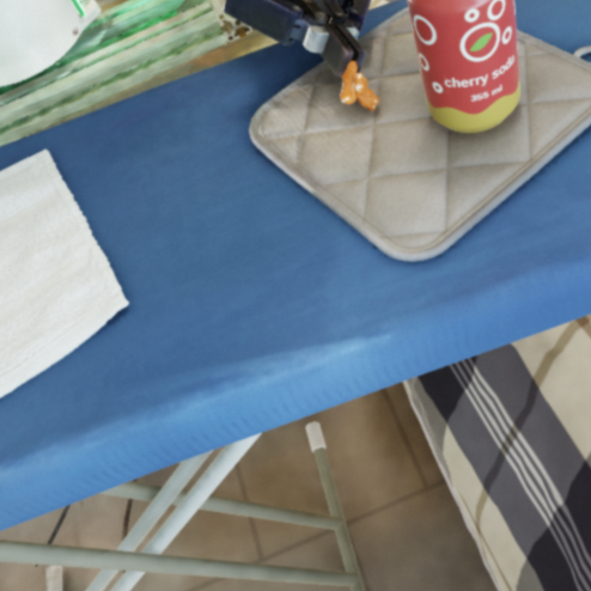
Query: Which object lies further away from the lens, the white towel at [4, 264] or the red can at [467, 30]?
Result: white towel
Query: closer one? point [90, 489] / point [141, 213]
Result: point [90, 489]
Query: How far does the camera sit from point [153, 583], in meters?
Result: 1.334
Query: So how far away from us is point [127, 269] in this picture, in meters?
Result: 0.517
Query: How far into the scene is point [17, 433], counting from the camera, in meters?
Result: 0.459
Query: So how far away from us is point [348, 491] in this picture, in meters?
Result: 1.323
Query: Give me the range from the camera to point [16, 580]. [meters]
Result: 1.412
